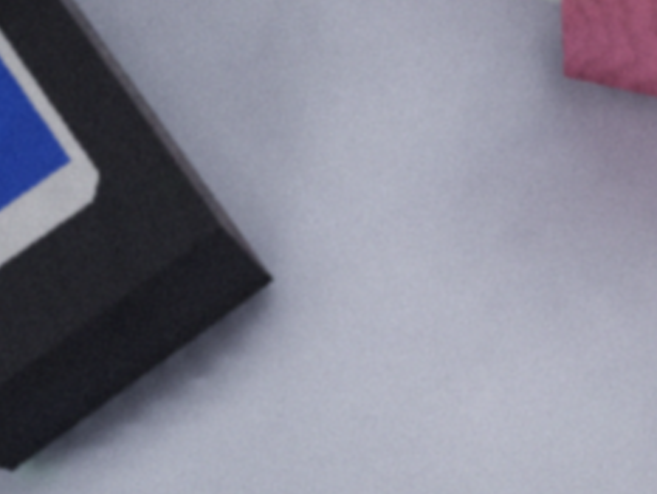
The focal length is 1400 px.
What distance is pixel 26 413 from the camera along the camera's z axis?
0.308 m

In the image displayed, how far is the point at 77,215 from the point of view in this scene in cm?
29.3

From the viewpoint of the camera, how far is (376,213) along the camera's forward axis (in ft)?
1.101

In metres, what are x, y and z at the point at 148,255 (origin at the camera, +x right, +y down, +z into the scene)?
(-0.036, 0.001, 0.289)

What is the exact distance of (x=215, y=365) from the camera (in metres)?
0.334

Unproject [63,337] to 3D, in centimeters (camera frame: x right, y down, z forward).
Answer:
(-5.1, 1.7, 28.7)

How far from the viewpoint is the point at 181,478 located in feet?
1.079

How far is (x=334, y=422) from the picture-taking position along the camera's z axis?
0.326 metres

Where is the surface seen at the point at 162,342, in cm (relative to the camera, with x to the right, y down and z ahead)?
(-3.6, 2.1, 32.2)

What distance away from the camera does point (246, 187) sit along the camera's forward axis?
1.124 feet

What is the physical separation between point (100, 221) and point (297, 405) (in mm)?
67

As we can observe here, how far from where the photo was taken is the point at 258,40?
351 mm

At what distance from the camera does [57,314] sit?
289 mm
